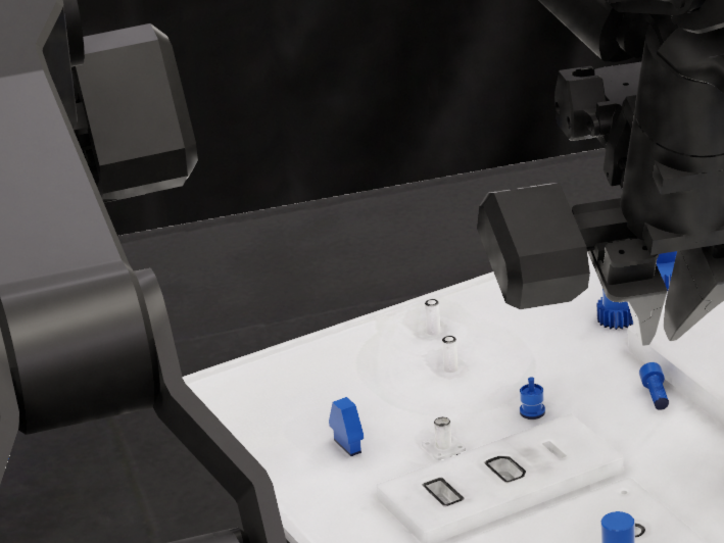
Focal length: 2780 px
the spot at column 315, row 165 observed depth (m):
2.58
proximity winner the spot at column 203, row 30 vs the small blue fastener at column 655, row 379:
small blue fastener at column 655, row 379
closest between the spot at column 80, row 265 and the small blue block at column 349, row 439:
spot at column 80, row 265
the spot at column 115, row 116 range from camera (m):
1.06
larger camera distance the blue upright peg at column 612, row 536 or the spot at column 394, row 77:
spot at column 394, row 77
